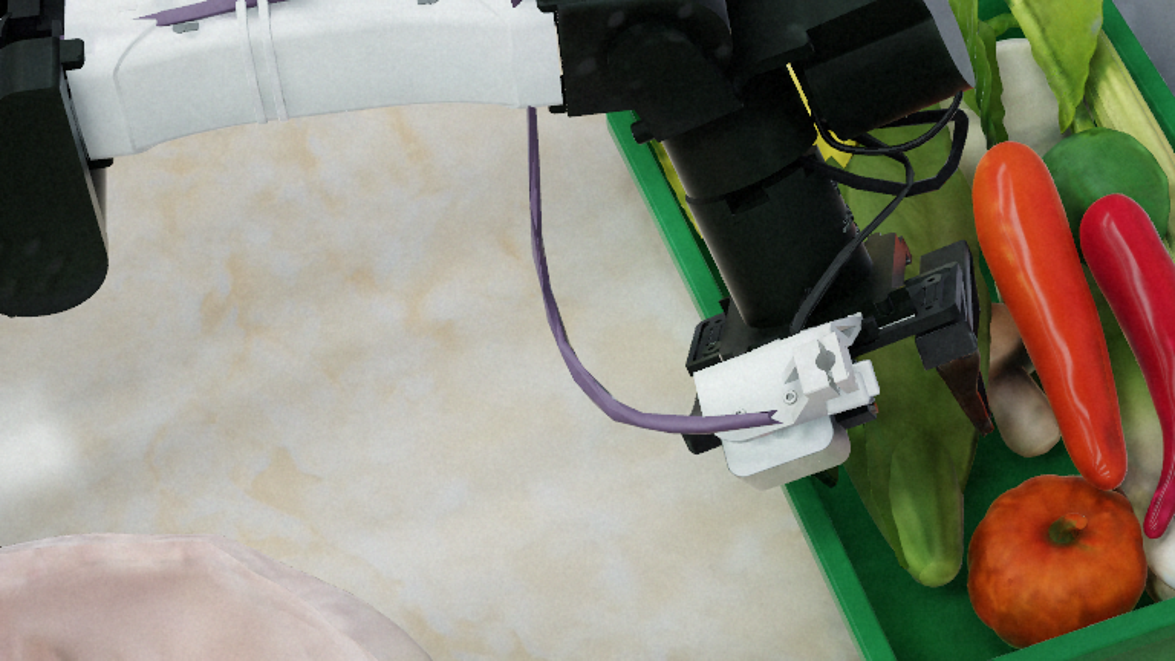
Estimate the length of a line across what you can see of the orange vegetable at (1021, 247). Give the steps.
Actual span ≈ 3.9 cm
Edges: (985, 259), (1070, 231)
Span in the image = √((1070 − 985)² + (259 − 231)²) = 89 px
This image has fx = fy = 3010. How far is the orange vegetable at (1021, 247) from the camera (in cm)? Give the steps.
Distance from the camera = focal length × actual span ÷ span in the image = 3010 × 3.9 ÷ 89 = 131.9 cm
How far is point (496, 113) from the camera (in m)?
1.515
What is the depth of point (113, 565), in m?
1.015
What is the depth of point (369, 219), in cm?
147.7
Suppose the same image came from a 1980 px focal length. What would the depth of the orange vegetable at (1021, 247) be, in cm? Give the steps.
Distance from the camera = focal length × actual span ÷ span in the image = 1980 × 3.9 ÷ 89 = 86.8 cm
